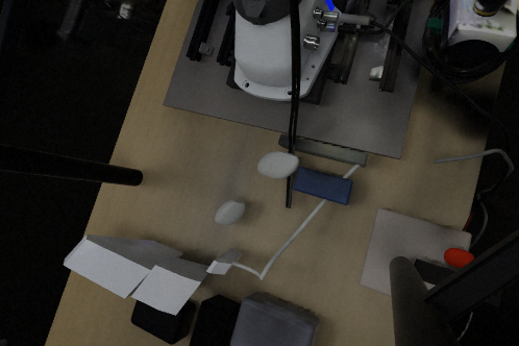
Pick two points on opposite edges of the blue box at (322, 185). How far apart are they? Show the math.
Actual span ~ 8.9 cm
Endpoints: (296, 178), (352, 193)
Span in the image = sqrt((352 - 296)**2 + (193 - 178)**2) = 58 px
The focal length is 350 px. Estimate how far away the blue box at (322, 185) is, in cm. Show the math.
Depth = focal length * actual span / span in the image = 350 * 8.9 / 58 = 53.7 cm
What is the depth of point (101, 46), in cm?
199.1
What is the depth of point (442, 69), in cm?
52.6
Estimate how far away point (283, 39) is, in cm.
51.1
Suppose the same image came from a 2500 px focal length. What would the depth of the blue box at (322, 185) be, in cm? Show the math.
Depth = focal length * actual span / span in the image = 2500 * 8.9 / 58 = 383.6 cm
